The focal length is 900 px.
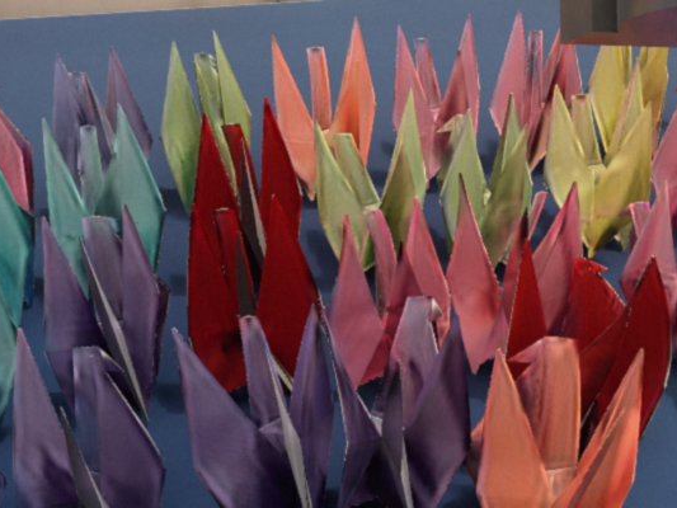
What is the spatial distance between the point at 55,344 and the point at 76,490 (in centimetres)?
4.8

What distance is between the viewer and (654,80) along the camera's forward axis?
36.4 cm

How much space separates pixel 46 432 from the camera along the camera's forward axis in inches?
8.21

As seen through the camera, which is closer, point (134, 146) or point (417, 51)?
point (134, 146)

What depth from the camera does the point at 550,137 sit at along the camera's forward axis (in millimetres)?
317

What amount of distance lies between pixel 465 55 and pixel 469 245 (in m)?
0.128

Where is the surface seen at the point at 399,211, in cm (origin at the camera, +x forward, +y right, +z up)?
(29.7, 2.0, 1.4)

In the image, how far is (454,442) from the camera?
0.224 m

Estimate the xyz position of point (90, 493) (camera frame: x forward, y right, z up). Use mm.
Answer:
(196, -54, -52)

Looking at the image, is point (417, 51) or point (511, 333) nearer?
point (511, 333)

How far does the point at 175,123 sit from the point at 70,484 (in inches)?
6.76

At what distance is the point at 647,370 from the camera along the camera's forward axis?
0.779 feet

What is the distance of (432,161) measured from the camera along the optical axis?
1.224 feet

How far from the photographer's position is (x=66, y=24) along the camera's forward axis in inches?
20.73

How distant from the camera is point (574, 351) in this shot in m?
0.218

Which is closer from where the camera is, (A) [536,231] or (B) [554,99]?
(B) [554,99]

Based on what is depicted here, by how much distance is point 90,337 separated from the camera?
25.4cm

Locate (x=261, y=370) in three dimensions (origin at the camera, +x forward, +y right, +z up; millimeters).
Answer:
(232, -20, -30)

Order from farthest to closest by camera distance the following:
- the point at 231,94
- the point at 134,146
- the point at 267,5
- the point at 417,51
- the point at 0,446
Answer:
the point at 267,5
the point at 417,51
the point at 231,94
the point at 134,146
the point at 0,446

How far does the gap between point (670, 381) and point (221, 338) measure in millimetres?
144

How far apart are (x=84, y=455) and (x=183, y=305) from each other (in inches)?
4.13

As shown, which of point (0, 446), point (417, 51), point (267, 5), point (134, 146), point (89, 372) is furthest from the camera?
point (267, 5)
